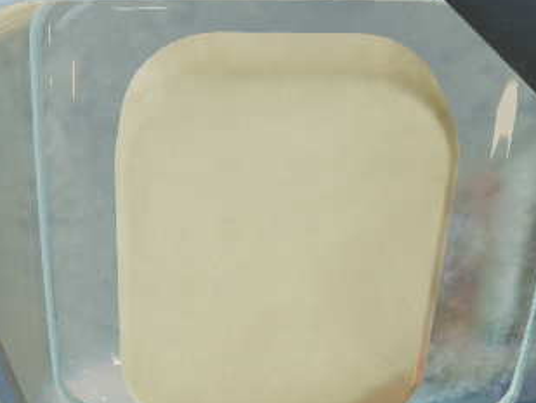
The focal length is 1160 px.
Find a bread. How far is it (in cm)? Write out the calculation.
Pixel: (217, 233)
Edges: (116, 232), (447, 236)
Size in the image = √((447 - 116)² + (236 - 232)²) = 331 px
True size ≈ 6.7 cm
Depth = focal length × true size / size in the image = 1160 × 6.7 / 331 = 23.5 cm
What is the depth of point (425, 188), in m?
0.229
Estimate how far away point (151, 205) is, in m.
0.234
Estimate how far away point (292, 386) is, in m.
0.259
